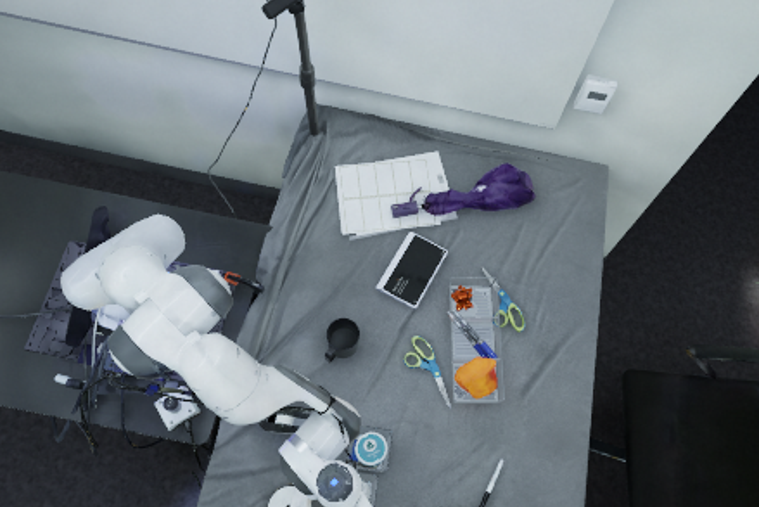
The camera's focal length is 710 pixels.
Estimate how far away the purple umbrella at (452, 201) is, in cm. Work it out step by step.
Actual span ≈ 39.8 cm
Endpoints: (396, 217), (532, 180)
Span in the image = √((532 - 396)² + (217 - 180)²) = 141 px
Distance = focal length · actual span / span in the image = 710 · 39.8 / 141 = 200.4 cm
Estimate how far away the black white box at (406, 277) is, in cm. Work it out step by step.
Actual span ≈ 19.3 cm
Endpoints: (395, 298), (428, 240)
Span in the image = √((428 - 395)² + (298 - 240)²) = 67 px
Distance = focal length · actual span / span in the image = 710 · 19.3 / 67 = 204.5 cm
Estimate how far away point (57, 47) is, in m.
2.122
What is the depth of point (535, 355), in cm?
189.3
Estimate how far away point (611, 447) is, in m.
2.424
